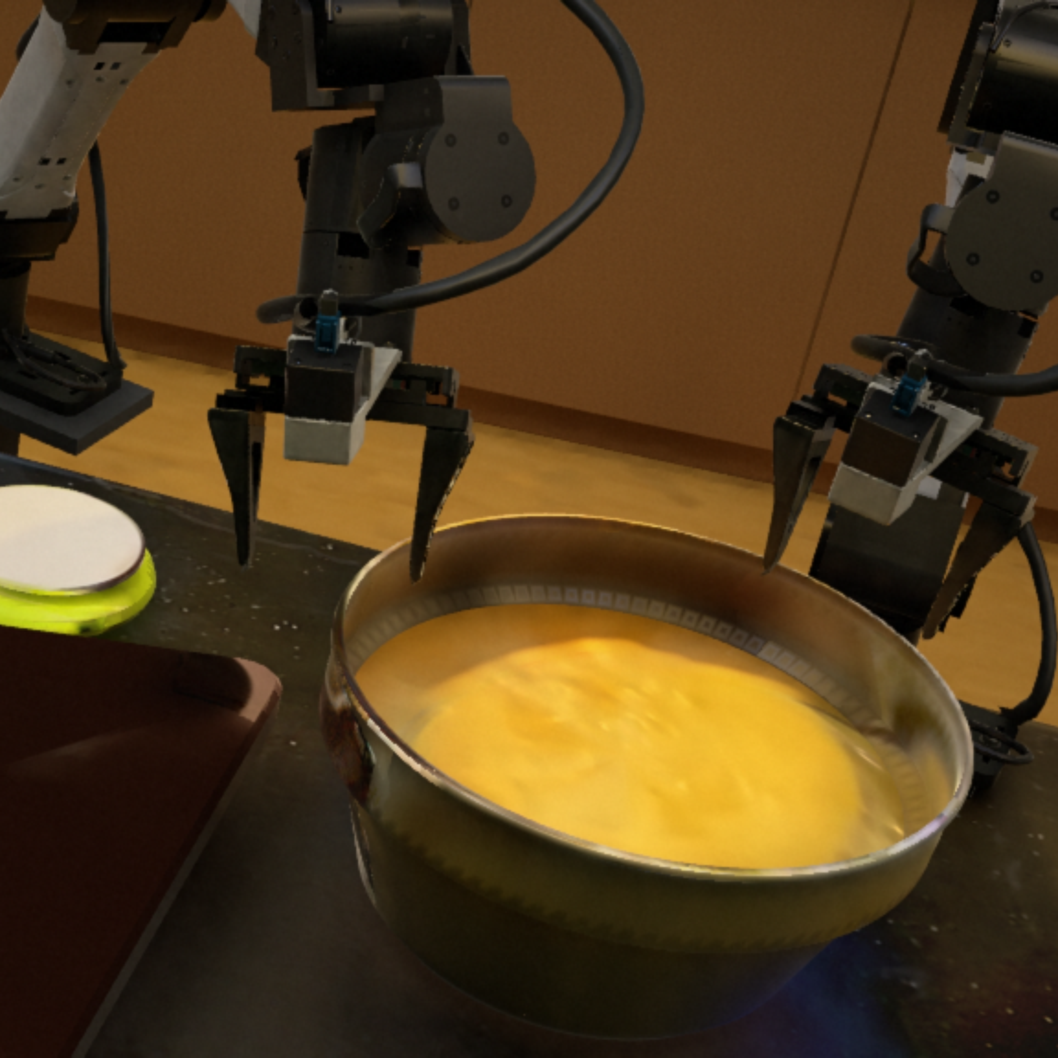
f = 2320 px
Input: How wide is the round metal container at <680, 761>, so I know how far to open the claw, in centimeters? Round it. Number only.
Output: 28
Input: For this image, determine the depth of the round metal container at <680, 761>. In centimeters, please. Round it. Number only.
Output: 113
